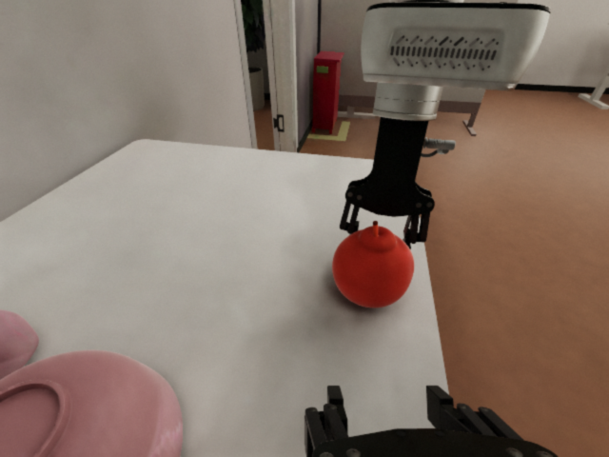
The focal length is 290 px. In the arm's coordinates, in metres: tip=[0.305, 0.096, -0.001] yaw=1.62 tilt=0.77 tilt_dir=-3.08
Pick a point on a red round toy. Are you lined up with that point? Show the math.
Red round toy: at (365, 263)
Going straight down, the gripper lands at: (367, 442)
Error right in the picture ≈ 0.011 m
Error up in the picture ≈ 0.124 m
Picture right, in the arm's axes = (cos(yaw), sin(yaw)) = (cos(1.62), sin(1.62)) = (-0.049, 0.999)
Picture up, in the arm's axes = (-sin(yaw), cos(yaw)) = (-0.999, -0.049)
Move = error right · picture right + error up · picture up = 0.011 · (-0.049, 0.999) + 0.124 · (-0.999, -0.049) = (-0.124, 0.005) m
New position = tip + move = (0.305, 0.096) + (-0.124, 0.005) = (0.181, 0.101) m
Length of the move = √((-0.124)² + 0.005²) = 0.124 m
Lined up (within 0.02 m)? 0.124 ≥ 0.02, so no
